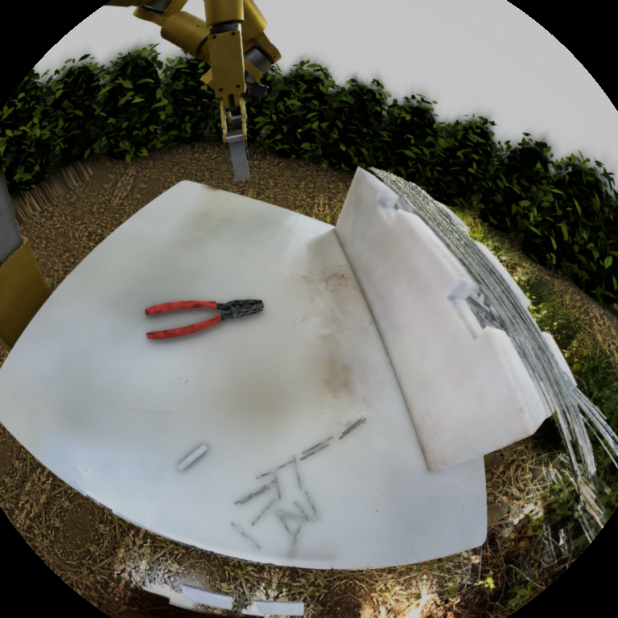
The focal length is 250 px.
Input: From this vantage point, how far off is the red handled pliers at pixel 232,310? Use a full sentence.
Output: The depth at the red handled pliers at pixel 232,310 is 38.3 cm.
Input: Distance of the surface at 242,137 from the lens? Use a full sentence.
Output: The surface at 242,137 has a depth from the camera of 26.7 cm.
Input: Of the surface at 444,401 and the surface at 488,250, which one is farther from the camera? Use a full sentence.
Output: In terms of distance to the camera, between the surface at 488,250 and the surface at 444,401 the larger belongs to the surface at 488,250.
